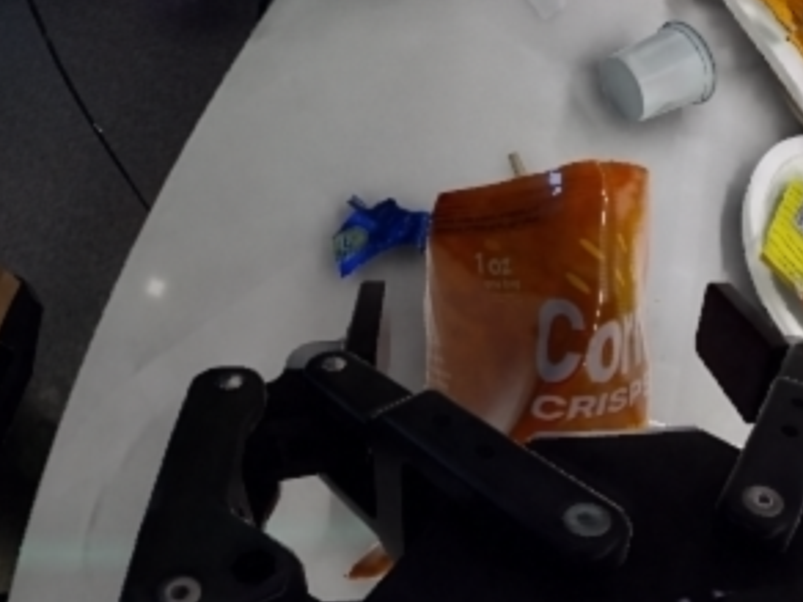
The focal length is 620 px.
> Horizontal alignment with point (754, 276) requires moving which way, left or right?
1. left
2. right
2. right
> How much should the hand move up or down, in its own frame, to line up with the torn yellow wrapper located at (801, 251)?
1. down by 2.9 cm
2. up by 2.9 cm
1. down by 2.9 cm
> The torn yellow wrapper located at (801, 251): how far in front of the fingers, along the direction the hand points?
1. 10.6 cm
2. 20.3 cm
1. 10.6 cm
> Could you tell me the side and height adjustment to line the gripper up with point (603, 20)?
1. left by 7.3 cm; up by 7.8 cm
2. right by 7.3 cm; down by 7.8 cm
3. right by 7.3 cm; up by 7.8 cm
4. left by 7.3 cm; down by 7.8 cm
3. right by 7.3 cm; up by 7.8 cm
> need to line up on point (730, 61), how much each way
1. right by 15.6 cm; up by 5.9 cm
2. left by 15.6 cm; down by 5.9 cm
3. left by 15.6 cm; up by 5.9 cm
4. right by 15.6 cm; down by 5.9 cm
1. right by 15.6 cm; up by 5.9 cm
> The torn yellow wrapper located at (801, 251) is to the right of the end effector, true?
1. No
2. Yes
2. Yes
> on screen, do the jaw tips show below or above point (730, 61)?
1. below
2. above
1. below
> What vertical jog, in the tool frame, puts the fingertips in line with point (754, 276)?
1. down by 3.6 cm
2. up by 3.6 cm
1. down by 3.6 cm
